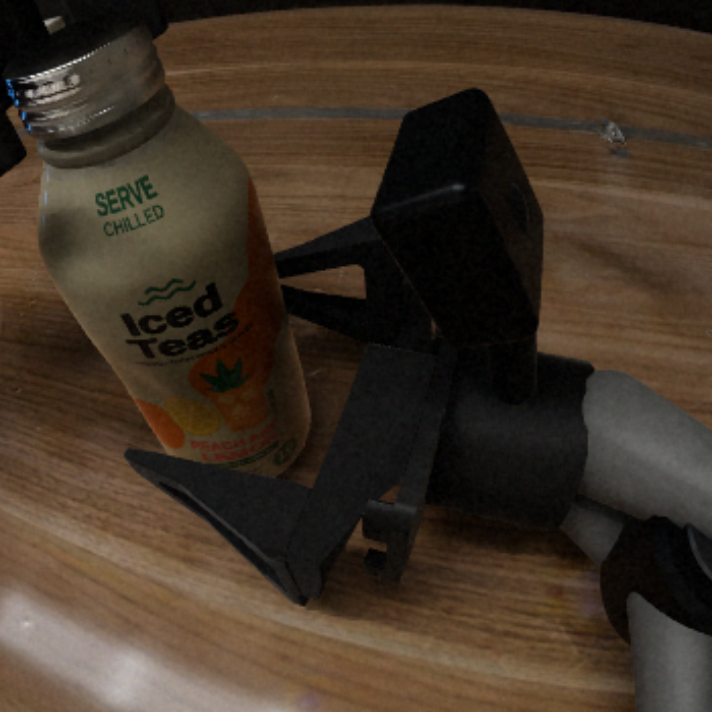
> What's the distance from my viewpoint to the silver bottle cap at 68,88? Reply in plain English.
Maybe 0.097 m.
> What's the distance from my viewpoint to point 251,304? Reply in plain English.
Maybe 0.157 m.
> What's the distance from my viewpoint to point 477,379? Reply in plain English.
Maybe 0.167 m.
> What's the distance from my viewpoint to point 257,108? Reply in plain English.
Maybe 0.436 m.
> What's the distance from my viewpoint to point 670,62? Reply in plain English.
Maybe 0.448 m.
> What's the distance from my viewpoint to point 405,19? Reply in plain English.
Maybe 0.534 m.
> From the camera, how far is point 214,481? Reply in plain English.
Close to 0.156 m.
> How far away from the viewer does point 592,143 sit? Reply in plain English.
Approximately 0.370 m.
